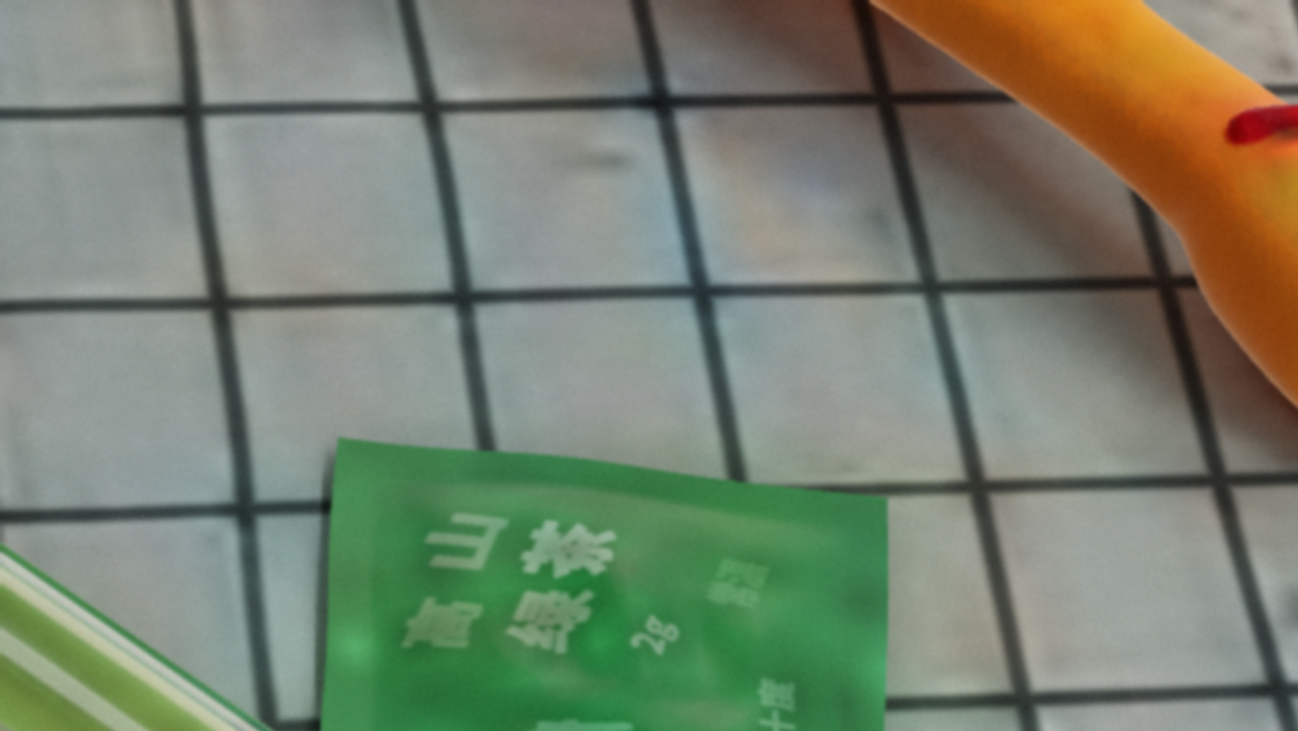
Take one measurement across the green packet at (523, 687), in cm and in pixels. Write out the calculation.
Actual size ≈ 8.3 cm
Endpoints: (326, 666), (883, 728)
Apparent size = √((883 − 326)² + (728 − 666)²) = 560 px
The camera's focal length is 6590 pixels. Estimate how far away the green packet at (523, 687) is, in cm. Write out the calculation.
Distance from the camera = focal length × actual size ÷ apparent size = 6590 × 8.3 ÷ 560 = 97.7 cm
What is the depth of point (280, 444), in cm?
101.2
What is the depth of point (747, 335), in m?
1.04
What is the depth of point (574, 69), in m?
1.08
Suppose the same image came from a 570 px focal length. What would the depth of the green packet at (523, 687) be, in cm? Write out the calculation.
Distance from the camera = focal length × actual size ÷ apparent size = 570 × 8.3 ÷ 560 = 8.4 cm
